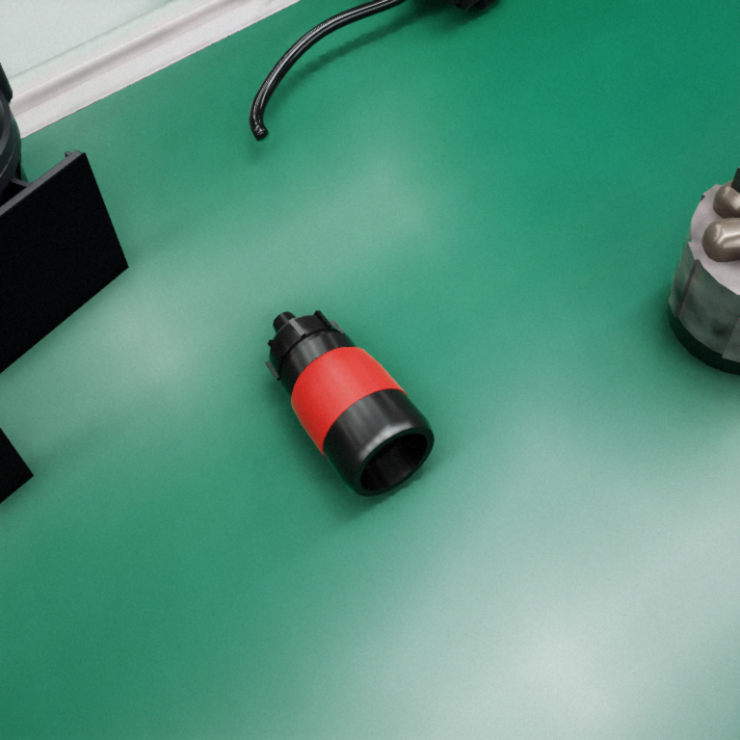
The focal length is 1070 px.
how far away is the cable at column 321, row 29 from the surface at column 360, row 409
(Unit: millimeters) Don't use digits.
two hundred ten millimetres
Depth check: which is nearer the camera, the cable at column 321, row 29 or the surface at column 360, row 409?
the surface at column 360, row 409
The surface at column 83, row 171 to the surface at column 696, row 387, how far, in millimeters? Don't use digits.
two hundred forty-three millimetres
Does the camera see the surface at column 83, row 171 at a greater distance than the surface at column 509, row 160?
no
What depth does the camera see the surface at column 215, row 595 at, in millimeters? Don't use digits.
three hundred seventy-three millimetres
